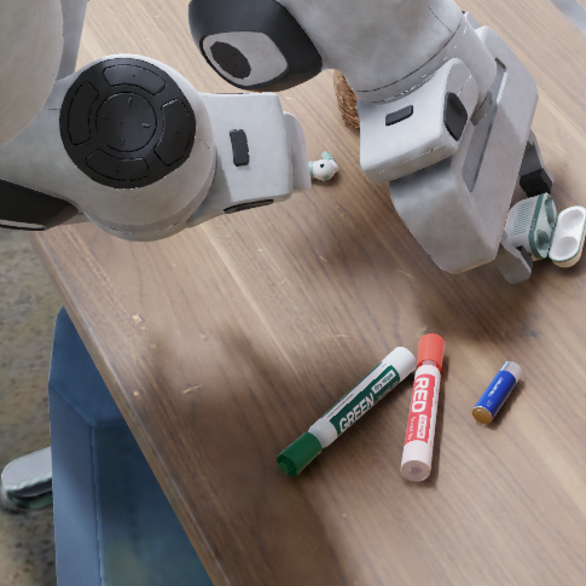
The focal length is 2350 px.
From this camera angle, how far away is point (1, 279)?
305.9cm

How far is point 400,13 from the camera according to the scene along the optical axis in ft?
4.86

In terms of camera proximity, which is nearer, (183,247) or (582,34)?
(183,247)

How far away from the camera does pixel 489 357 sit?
1527 mm

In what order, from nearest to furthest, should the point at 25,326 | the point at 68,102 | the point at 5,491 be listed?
the point at 68,102, the point at 5,491, the point at 25,326

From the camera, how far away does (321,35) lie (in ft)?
4.92

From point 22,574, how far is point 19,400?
297mm

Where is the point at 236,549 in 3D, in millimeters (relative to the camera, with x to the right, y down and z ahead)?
(-34, 153, 1409)

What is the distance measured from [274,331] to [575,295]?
20.2 cm

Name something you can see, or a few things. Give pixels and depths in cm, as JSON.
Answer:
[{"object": "red marker", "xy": [427, 376], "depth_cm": 149.2}, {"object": "blue aa battery", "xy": [504, 387], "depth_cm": 148.5}, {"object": "green marker", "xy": [396, 361], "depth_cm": 150.4}]

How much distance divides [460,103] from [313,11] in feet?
0.36

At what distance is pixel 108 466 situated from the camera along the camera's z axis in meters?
2.28

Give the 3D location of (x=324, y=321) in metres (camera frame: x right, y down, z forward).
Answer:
(0.021, 0.019, 1.568)

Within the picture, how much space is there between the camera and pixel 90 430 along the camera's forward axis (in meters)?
2.26

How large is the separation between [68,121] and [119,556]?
1.17 metres

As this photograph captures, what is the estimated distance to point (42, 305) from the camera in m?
3.01

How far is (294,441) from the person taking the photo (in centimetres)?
145.8

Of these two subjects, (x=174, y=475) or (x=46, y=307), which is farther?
(x=46, y=307)
